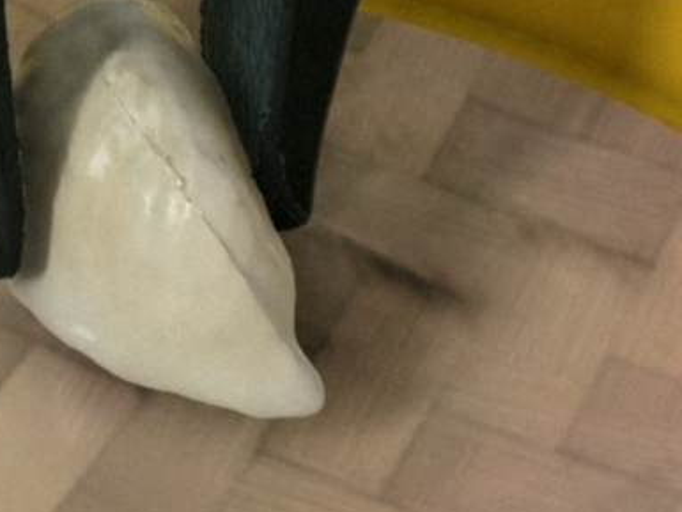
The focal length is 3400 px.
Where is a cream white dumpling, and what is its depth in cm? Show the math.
Position in the image: (181, 263)
Opposite edges: (48, 23), (198, 399)
Size in pixels = √((198 − 48)² + (399 − 23)²) = 405 px
Actual size ≈ 4.5 cm
Distance = focal length × actual size ÷ size in pixels = 3400 × 4.5 ÷ 405 = 37.8 cm
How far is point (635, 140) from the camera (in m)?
0.393
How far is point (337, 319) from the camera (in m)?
0.381
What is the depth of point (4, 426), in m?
0.372
